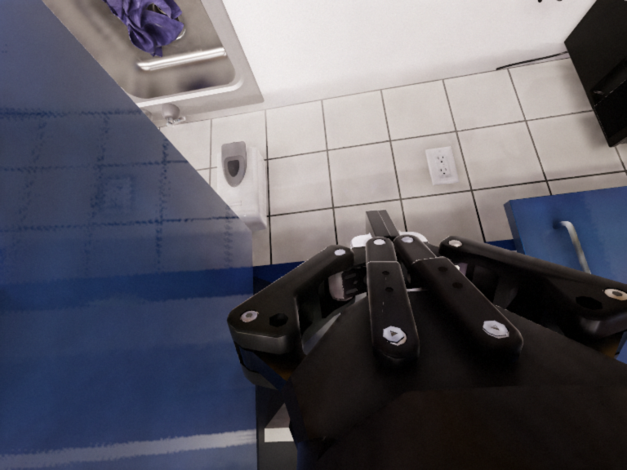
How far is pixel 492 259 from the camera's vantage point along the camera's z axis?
0.340ft

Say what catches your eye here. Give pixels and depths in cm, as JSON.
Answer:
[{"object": "purple cloth", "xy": [136, 19], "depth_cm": 75.0}]

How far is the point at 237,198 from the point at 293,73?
42.4 cm

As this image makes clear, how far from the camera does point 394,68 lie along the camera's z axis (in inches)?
34.43

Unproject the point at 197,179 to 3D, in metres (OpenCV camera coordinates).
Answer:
(-0.114, -0.054, 0.277)

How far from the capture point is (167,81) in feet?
3.01

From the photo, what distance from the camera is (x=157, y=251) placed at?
0.651 feet

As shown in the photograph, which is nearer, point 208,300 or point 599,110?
point 208,300

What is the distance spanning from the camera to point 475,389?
1.55 inches

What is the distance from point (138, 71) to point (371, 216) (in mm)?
1110

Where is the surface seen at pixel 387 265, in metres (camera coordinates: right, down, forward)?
(0.026, 0.011, 0.099)

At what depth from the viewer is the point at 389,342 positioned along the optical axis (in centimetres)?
7.1

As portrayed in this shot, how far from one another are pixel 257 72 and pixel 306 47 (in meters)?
0.17

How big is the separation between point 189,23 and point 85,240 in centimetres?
95.2

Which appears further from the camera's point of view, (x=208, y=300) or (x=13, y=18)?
(x=208, y=300)

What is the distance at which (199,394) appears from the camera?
0.790ft

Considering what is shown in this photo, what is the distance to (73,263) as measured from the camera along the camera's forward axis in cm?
13.1
